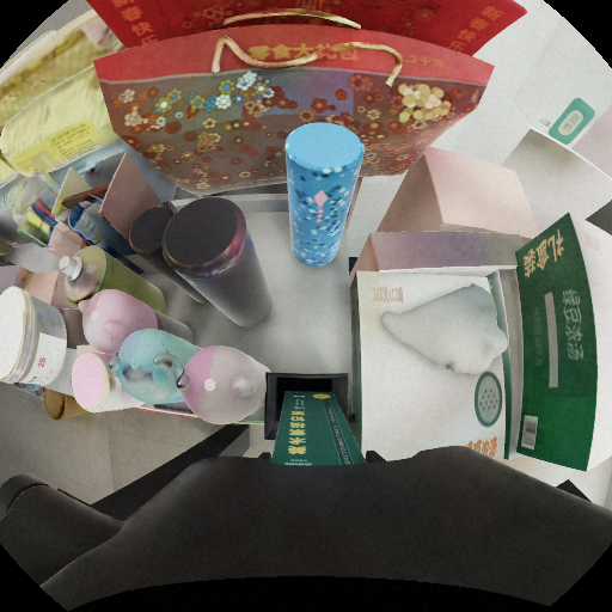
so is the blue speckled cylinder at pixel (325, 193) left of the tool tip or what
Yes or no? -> No
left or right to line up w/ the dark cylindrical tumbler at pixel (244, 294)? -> left
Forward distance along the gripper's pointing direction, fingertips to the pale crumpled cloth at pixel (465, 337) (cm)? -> 14.6
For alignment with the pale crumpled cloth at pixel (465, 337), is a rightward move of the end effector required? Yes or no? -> Yes
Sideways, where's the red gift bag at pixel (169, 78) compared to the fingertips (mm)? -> left: 131
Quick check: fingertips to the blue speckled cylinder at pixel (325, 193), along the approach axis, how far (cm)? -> 10.9
